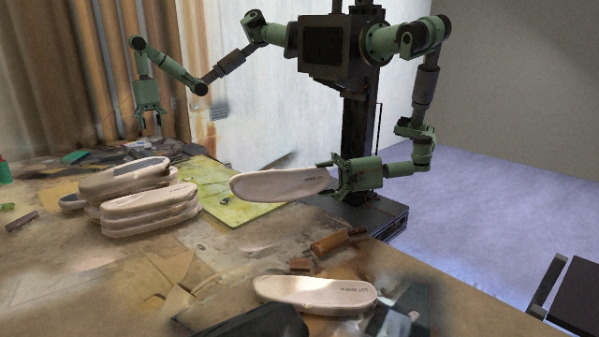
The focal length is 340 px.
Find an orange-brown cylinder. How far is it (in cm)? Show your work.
Position in the image: (321, 251)
Edge pixels: (311, 252), (348, 234)
Apparent span = √((348 - 311)² + (252 - 234)²) = 41 px
Physical span ≈ 11.3 cm
Depth = focal length · physical span / apparent span = 340 · 11.3 / 41 = 93.7 cm
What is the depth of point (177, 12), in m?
1.77
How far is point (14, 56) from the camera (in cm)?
138.4
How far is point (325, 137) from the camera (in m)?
2.93
